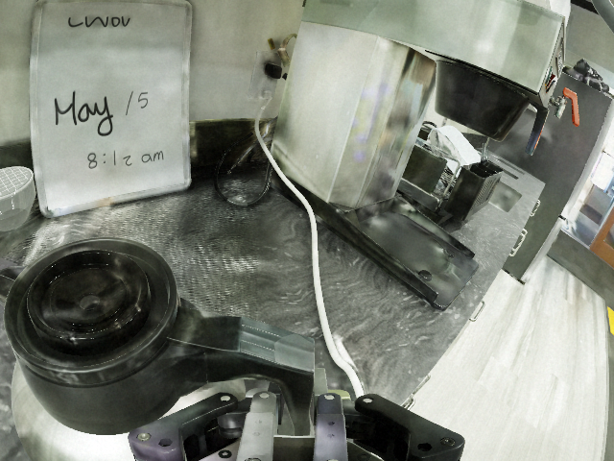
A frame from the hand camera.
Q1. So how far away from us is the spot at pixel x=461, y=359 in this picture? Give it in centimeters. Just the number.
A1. 142.9

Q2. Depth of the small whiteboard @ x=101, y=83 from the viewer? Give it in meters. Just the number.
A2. 0.386

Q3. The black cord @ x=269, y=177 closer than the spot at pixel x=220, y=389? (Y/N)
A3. N.

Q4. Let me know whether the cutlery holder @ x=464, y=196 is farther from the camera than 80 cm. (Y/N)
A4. N.

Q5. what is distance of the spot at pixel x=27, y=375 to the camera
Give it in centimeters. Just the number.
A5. 8.7

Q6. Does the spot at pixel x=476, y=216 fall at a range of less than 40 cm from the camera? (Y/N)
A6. N.

